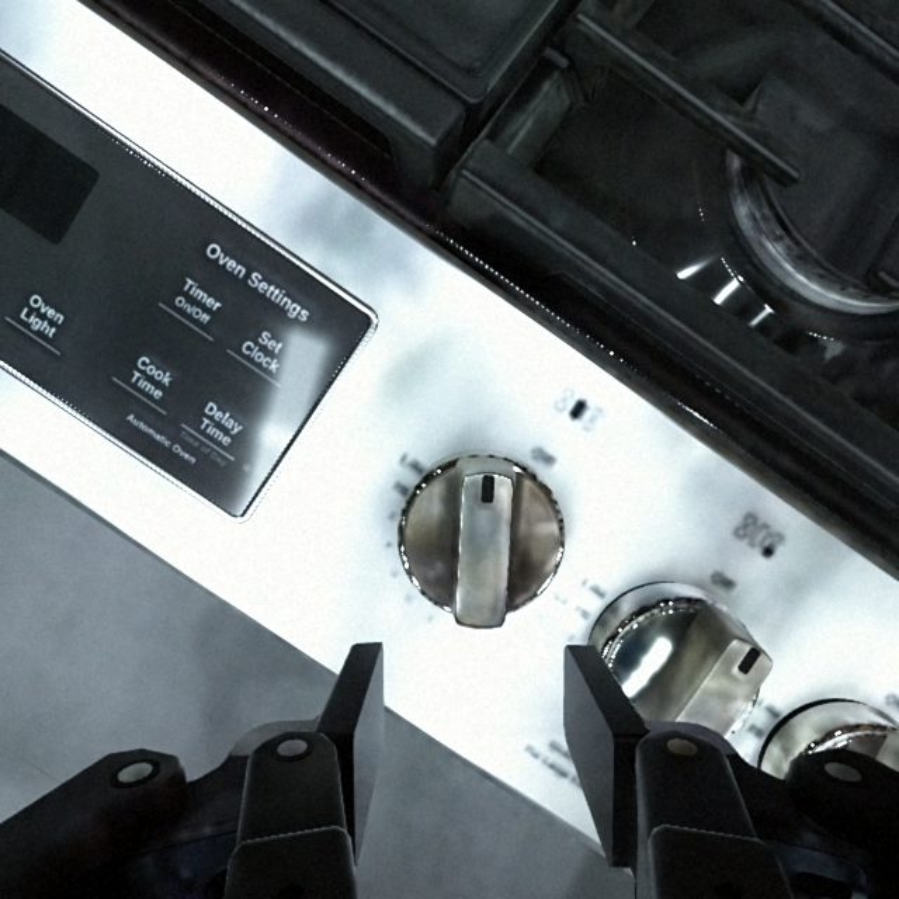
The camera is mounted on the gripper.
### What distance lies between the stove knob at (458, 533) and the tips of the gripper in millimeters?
39mm

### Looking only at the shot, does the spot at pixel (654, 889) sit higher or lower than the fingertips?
lower

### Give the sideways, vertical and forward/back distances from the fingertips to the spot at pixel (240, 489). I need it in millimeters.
71mm to the left, then 33mm up, then 65mm forward

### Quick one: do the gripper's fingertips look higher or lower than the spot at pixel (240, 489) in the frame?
lower

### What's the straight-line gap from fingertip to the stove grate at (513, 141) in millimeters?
157mm

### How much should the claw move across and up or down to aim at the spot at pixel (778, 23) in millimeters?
144mm to the right, then 232mm up

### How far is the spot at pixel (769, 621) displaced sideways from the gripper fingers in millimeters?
97mm to the right

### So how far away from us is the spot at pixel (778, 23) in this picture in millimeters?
275mm

